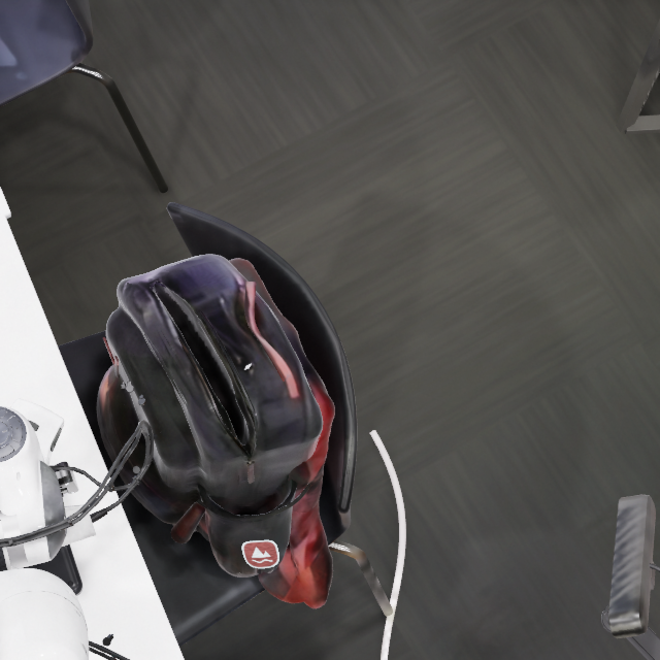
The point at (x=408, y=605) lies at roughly 3.50 meters from the camera.
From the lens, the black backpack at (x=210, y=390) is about 2.65 meters away.
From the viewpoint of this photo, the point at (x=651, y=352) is 3.66 meters away.
